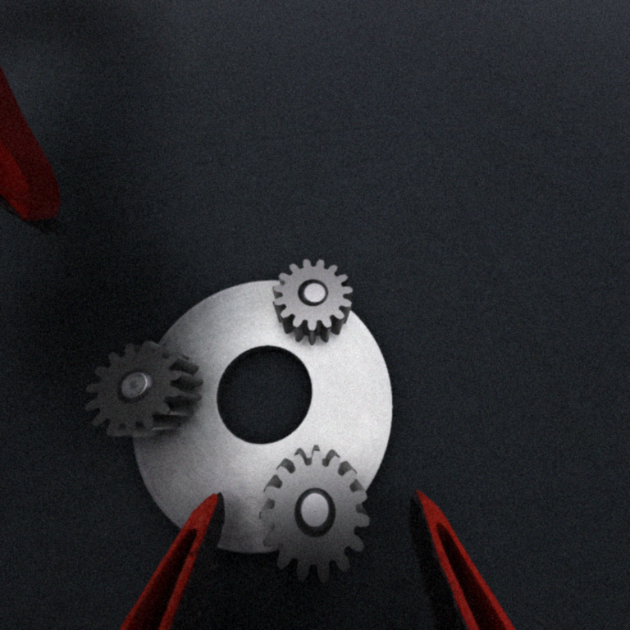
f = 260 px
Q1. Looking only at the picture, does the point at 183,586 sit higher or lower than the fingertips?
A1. lower

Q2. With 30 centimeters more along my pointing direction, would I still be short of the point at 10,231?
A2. no

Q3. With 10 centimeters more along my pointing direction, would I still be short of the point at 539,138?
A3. yes

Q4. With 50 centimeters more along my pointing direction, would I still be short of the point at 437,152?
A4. no

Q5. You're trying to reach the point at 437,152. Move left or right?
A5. right

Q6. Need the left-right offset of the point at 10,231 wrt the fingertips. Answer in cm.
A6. 22.0 centimeters left

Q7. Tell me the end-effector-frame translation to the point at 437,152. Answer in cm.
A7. 10.5 centimeters right; 14.3 centimeters up; 20.0 centimeters forward

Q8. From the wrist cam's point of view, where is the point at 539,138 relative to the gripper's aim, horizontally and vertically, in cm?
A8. 20.0 centimeters right; 15.6 centimeters up

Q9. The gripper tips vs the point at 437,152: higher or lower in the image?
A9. lower

